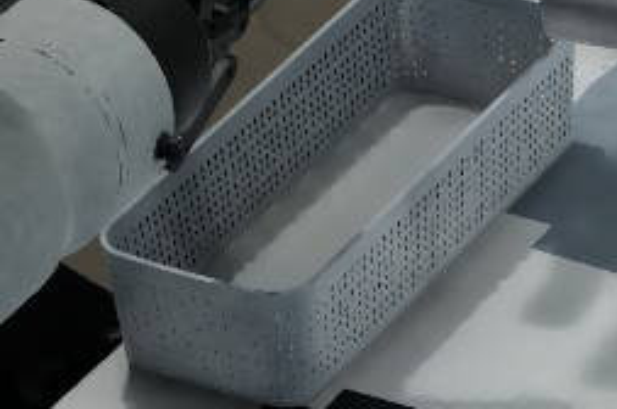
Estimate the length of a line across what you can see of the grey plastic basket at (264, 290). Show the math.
Physical span ≈ 11.4 cm
Edges: (249, 92), (435, 282)
Apparent span = √((435 - 249)² + (282 - 92)²) = 266 px
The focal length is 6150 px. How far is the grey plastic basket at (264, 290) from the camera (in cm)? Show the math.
Distance from the camera = focal length · physical span / apparent span = 6150 · 11.4 / 266 = 263.6 cm
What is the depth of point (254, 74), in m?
4.129
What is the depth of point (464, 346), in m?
2.497
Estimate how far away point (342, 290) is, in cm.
245.8
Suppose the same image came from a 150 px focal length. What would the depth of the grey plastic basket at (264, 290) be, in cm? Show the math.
Distance from the camera = focal length · physical span / apparent span = 150 · 11.4 / 266 = 6.4 cm
